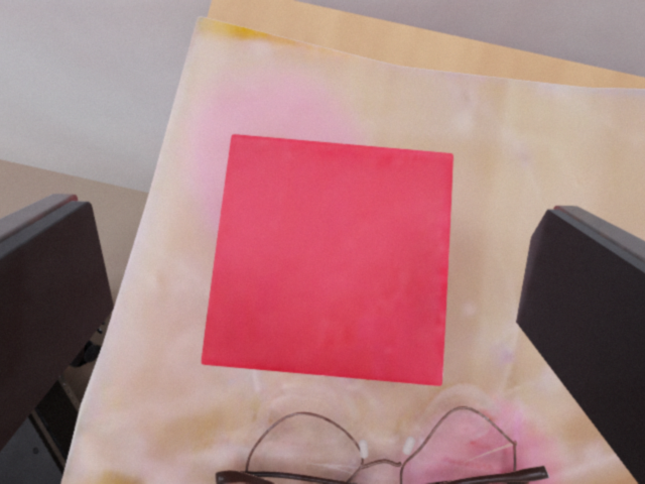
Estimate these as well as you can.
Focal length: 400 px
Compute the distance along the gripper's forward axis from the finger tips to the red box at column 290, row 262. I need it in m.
around 0.032 meters
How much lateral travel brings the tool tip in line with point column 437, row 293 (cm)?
3.4 centimeters right
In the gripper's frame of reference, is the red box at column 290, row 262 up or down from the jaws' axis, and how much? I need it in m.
0.017 meters down
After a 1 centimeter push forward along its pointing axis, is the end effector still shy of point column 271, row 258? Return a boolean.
true
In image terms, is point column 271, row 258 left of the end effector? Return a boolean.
true
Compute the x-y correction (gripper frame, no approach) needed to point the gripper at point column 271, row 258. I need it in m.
0.012 meters left, 0.016 meters down
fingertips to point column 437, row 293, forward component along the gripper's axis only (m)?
around 0.027 meters
